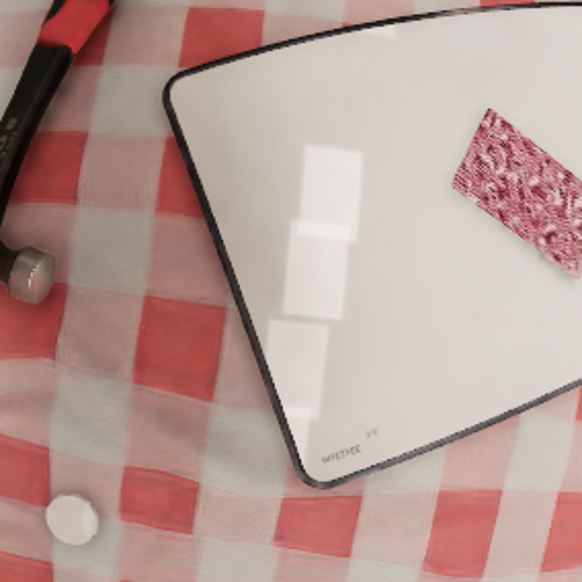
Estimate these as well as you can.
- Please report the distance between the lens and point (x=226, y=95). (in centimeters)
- It's 24.7 centimeters away.
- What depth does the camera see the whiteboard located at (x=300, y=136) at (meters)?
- Approximately 0.249 meters.
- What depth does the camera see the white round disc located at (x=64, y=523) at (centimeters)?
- It's roughly 22.5 centimeters from the lens.
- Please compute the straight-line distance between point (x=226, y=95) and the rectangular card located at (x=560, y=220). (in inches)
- Roughly 7.6 inches.
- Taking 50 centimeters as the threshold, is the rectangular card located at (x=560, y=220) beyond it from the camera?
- no
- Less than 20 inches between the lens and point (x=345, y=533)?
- yes
